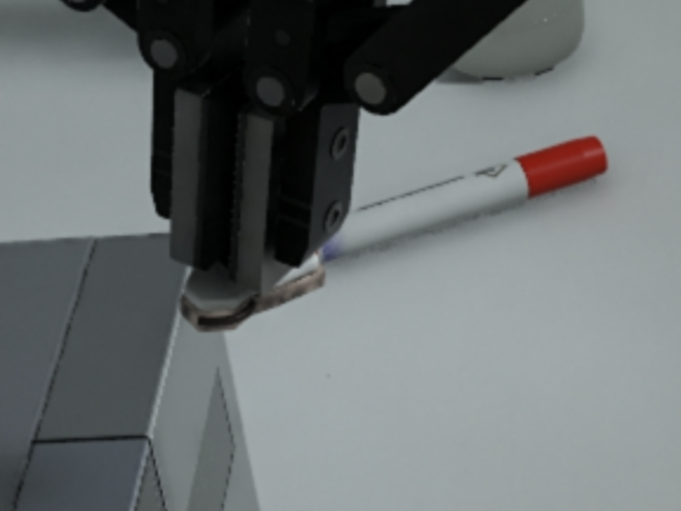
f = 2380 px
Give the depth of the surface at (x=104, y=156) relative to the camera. about 107 centimeters
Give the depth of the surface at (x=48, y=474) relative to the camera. about 46 centimeters
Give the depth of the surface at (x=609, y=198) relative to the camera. about 99 centimeters
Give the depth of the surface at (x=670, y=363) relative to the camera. about 89 centimeters
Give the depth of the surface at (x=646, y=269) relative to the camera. about 94 centimeters
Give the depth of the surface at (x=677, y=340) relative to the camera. about 90 centimeters
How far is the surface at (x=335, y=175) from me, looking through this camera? about 41 centimeters
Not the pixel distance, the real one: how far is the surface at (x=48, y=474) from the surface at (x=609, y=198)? about 56 centimeters
